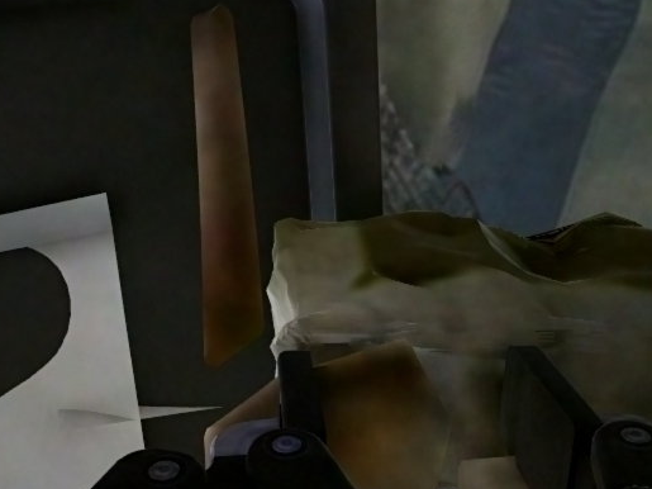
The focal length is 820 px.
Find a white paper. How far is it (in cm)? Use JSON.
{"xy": [65, 422], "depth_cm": 30.2}
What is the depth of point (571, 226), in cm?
22.5
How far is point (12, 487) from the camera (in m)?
0.31
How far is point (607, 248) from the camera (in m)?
0.21
